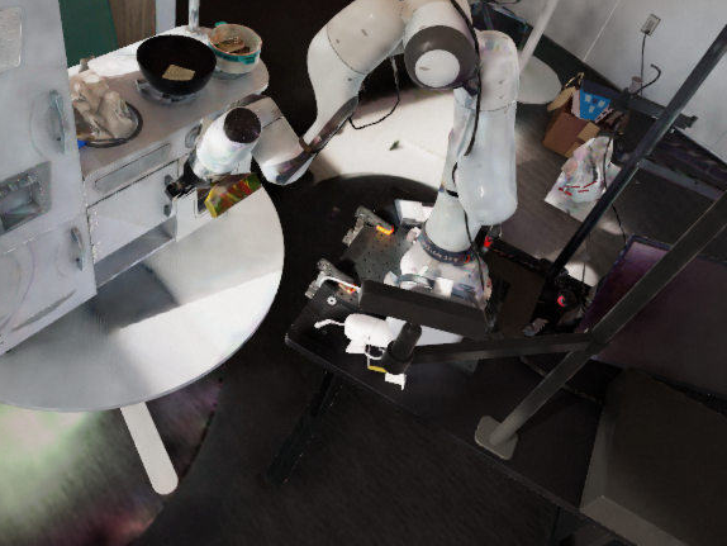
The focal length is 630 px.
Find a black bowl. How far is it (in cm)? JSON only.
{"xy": [153, 65], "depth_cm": 141.0}
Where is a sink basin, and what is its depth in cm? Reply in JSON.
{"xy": [139, 120], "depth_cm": 133.8}
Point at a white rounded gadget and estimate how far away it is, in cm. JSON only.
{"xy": [383, 336], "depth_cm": 137.4}
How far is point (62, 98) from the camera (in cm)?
104.9
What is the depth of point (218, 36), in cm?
149.5
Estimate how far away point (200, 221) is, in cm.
166.7
